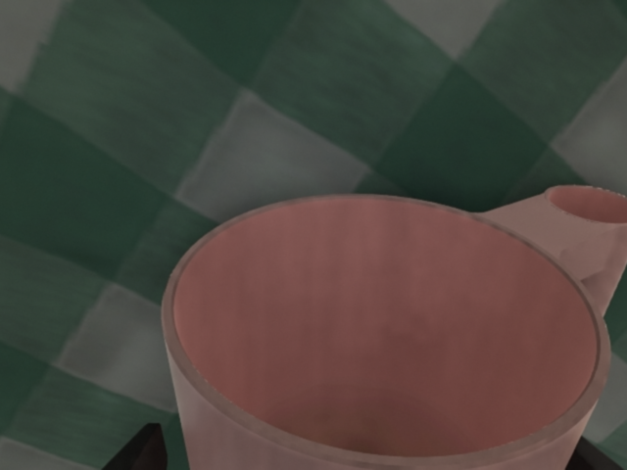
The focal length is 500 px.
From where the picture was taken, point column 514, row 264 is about 0.11m away.
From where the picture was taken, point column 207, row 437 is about 0.07m away.
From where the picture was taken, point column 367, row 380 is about 0.15m away.
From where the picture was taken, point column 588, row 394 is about 0.07m away.
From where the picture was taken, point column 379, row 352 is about 0.14m away.
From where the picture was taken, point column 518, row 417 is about 0.11m away.
